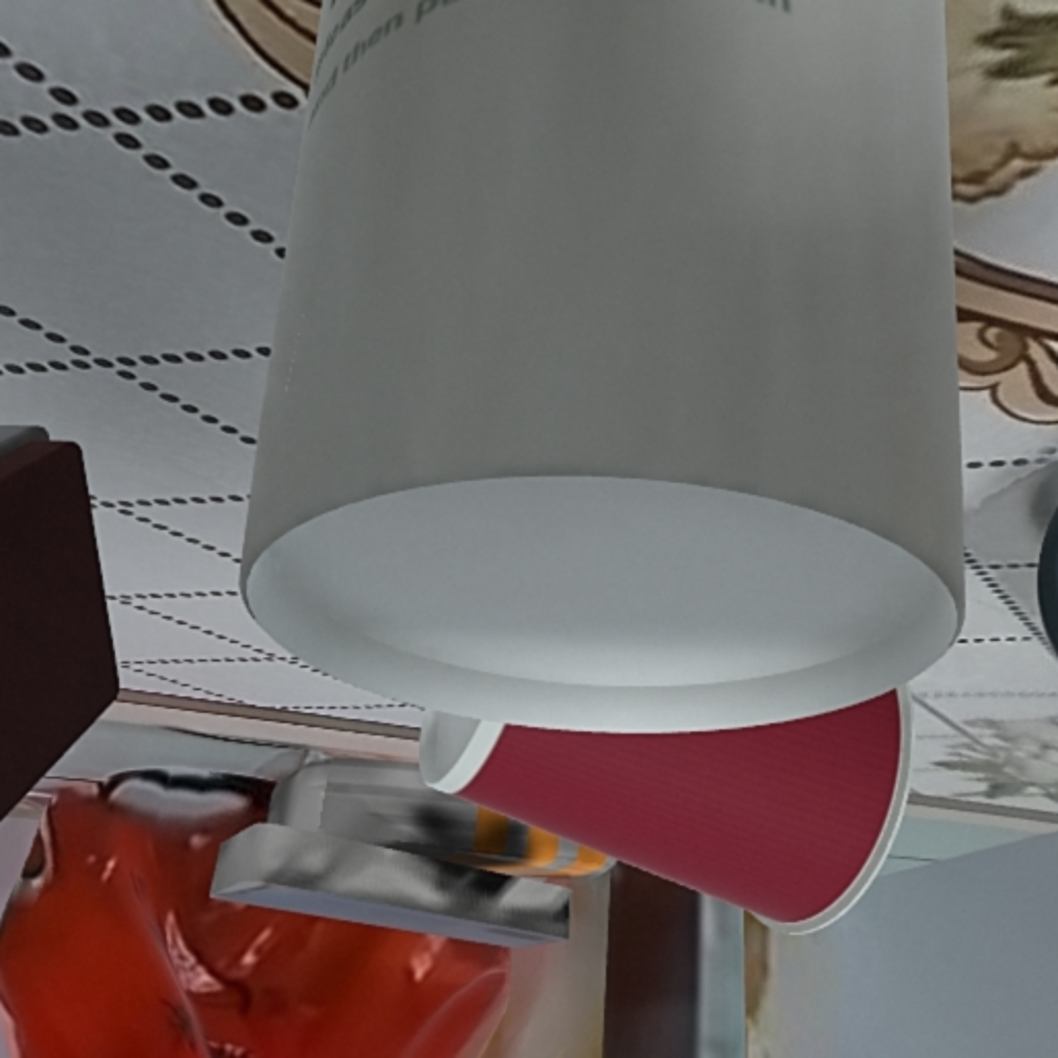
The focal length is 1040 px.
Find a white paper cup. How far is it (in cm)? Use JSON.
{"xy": [693, 214], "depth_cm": 6.3}
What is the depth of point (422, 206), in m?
0.07
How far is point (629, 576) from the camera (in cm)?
7.8
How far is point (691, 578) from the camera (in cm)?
7.8
